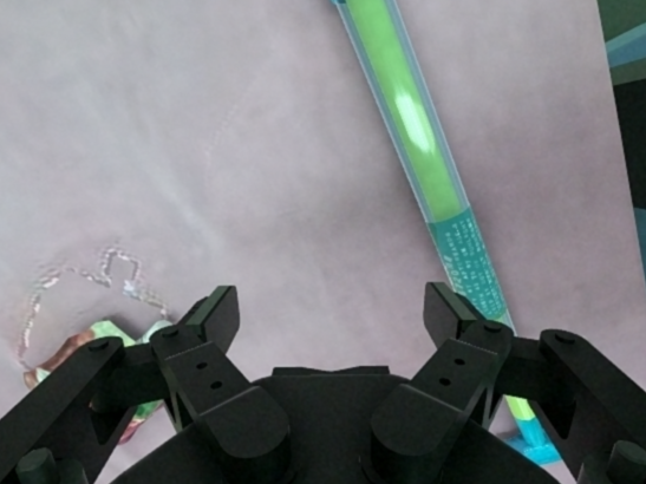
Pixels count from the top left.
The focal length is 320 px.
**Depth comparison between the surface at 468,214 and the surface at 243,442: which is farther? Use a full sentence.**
Of the pair the surface at 468,214 and the surface at 243,442, the one farther out is the surface at 468,214.

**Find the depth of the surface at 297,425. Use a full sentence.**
In camera coordinates, the surface at 297,425 has a depth of 65 mm.

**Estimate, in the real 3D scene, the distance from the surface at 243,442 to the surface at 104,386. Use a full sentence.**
distance from the surface at 243,442 to the surface at 104,386 is roughly 65 mm

